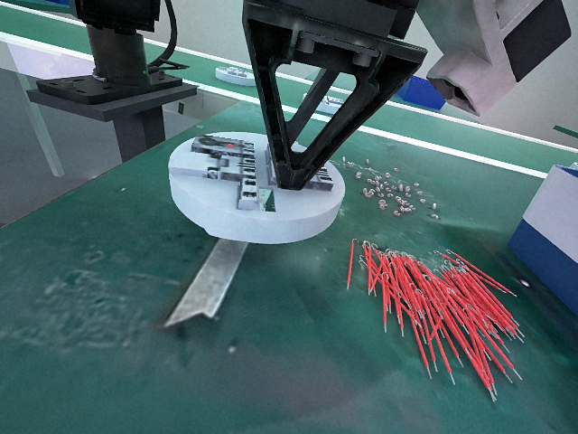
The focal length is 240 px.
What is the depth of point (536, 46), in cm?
11.1
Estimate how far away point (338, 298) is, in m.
0.135
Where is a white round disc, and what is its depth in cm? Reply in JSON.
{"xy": [227, 165], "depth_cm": 13.1}
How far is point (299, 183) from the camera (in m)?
0.132
